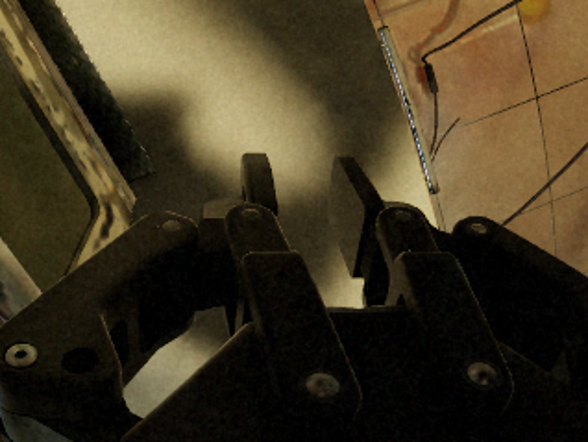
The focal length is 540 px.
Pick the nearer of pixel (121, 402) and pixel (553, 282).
Pixel (121, 402).

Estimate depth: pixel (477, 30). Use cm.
127.5 centimetres.

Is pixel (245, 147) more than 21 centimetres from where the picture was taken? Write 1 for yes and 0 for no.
1

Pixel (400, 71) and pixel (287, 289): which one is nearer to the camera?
Pixel (287, 289).

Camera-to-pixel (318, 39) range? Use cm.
36.0 centimetres.

